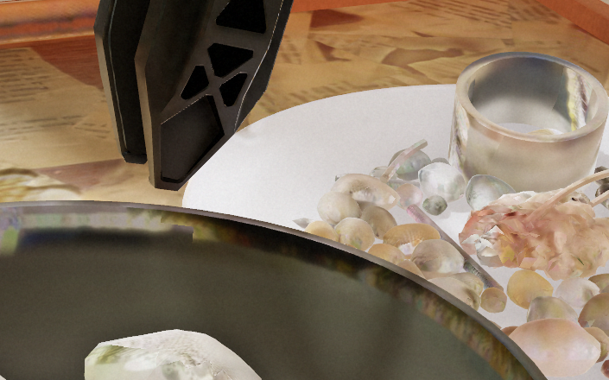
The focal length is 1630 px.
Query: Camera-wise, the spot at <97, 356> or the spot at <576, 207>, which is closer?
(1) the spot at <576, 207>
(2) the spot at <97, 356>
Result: 2
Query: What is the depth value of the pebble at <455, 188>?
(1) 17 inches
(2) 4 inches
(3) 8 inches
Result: 1
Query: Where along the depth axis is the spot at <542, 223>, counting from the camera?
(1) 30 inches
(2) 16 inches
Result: 2
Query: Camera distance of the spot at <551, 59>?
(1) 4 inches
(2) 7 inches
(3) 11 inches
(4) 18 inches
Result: 4
